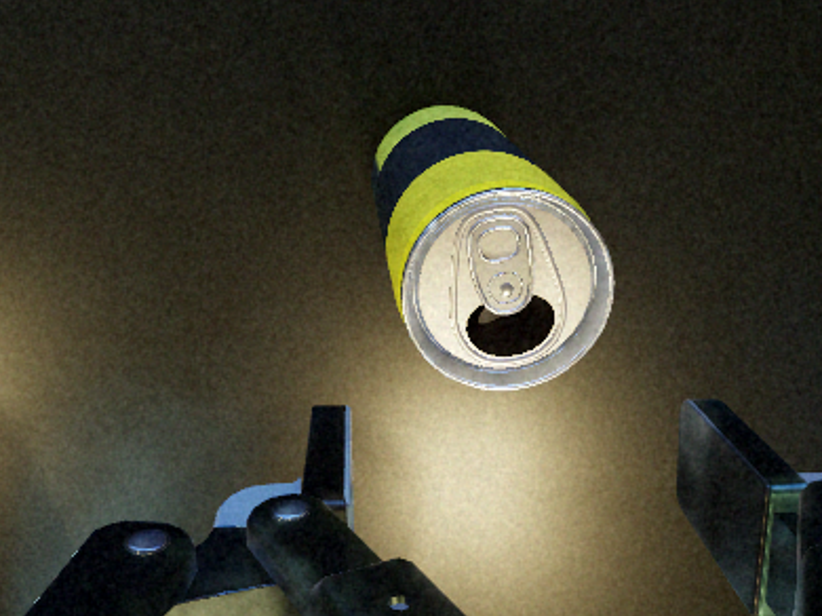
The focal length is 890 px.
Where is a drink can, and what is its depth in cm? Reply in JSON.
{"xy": [485, 262], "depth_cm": 22.2}
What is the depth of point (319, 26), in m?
0.332
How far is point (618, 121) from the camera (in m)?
0.351
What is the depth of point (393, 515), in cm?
40.5
